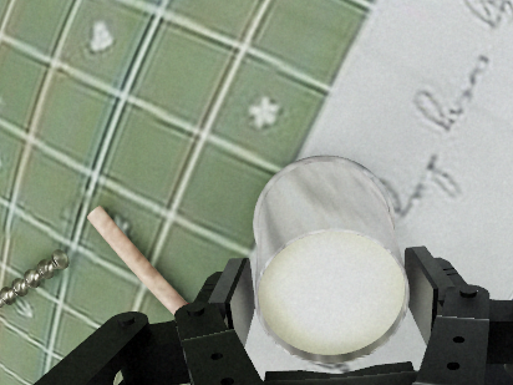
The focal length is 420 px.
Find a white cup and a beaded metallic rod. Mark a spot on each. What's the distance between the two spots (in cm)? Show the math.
White cup: at (331, 278), depth ≈ 13.7 cm
Beaded metallic rod: at (32, 275), depth ≈ 21.9 cm
Gap in the image plane ≈ 17.9 cm
Depth gap = 21.9 - 13.7 = 8.2 cm
Straight-line distance = sqrt(gap in the image plane^2 + depth gap^2) = sqrt(17.9^2 + 8.2^2) = 19.7 cm
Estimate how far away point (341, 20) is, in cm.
19.9
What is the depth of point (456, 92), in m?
0.204
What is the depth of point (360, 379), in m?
0.075
